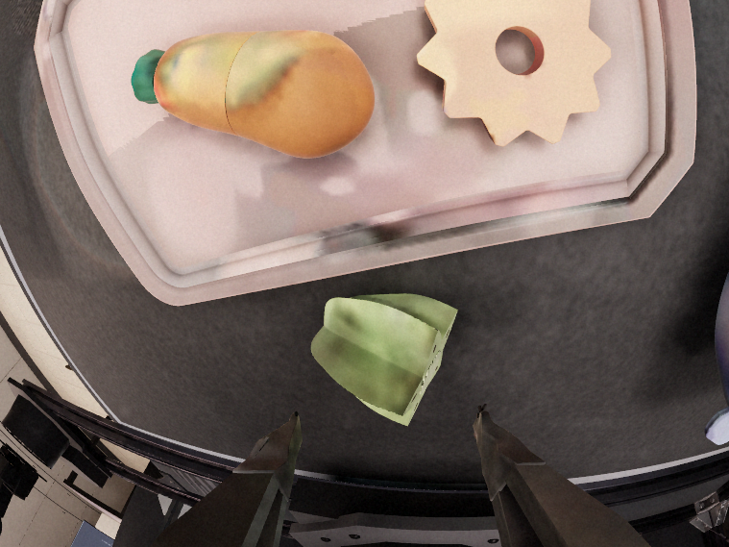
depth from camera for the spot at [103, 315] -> I'd estimate 183 mm.
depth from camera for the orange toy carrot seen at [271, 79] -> I'd estimate 65 mm.
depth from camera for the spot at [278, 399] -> I'd estimate 190 mm.
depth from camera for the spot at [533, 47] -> I'd estimate 76 mm.
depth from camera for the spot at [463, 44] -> I'd estimate 73 mm.
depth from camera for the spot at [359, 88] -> I'd estimate 71 mm.
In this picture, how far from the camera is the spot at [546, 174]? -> Approximately 96 mm.
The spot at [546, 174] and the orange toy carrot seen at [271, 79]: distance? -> It's about 82 mm.
